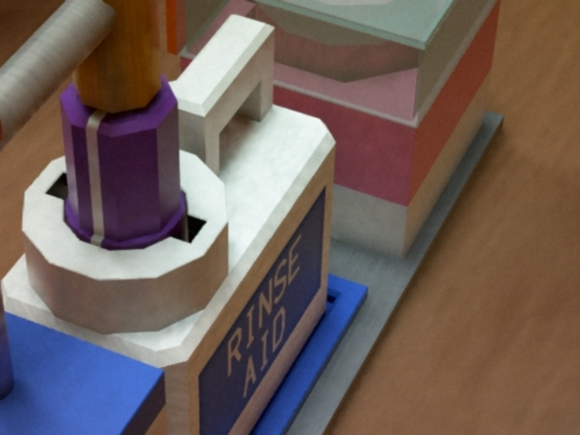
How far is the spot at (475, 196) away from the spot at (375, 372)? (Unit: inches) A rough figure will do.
4 inches

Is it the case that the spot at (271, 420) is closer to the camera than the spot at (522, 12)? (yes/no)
Yes

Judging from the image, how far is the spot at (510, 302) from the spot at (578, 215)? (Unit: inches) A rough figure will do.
2 inches

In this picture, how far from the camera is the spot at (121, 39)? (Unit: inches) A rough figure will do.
15 inches

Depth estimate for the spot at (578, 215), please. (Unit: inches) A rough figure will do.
23 inches

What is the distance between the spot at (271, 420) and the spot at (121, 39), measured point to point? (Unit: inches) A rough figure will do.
6 inches

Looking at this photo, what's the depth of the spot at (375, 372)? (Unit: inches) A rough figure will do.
20 inches

